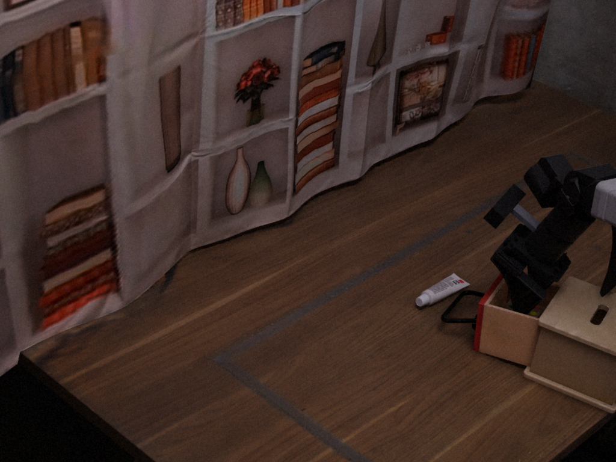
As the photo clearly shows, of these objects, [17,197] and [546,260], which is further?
[546,260]

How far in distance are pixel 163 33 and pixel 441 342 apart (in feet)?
2.141

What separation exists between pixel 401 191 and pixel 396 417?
0.648 meters

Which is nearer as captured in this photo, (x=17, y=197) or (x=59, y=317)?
(x=17, y=197)

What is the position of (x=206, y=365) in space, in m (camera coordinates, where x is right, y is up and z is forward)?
(-0.152, -0.201, 1.951)

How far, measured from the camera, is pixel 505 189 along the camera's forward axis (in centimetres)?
250.8

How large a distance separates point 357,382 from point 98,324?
40.6cm

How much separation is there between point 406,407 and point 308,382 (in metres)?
0.151

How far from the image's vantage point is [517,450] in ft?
6.163

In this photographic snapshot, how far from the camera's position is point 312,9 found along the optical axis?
2.122m

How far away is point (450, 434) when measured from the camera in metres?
1.890

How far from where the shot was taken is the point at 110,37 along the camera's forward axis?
5.880 feet

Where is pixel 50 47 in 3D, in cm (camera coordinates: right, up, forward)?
(-33.9, 24.2, 172.2)

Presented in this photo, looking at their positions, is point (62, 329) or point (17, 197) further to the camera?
point (62, 329)

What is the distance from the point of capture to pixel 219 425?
72.61 inches

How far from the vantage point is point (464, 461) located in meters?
1.845

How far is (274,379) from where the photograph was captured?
6.378 ft
